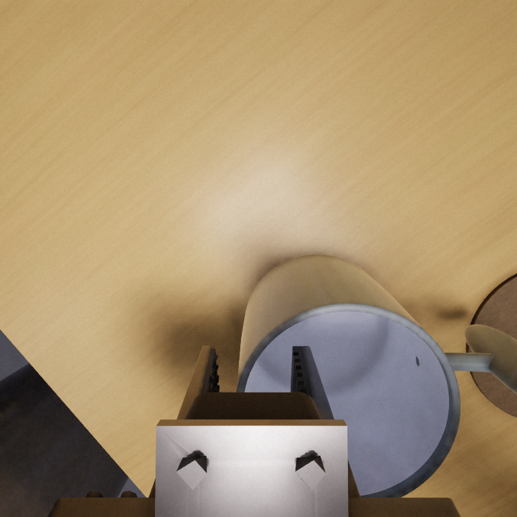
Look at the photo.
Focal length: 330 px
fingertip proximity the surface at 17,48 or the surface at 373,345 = the surface at 373,345
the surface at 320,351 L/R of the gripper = right
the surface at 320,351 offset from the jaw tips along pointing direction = 6 cm
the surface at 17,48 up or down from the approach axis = up
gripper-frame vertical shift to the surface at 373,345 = down: 3 cm
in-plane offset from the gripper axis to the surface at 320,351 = right: 4 cm and down: 3 cm
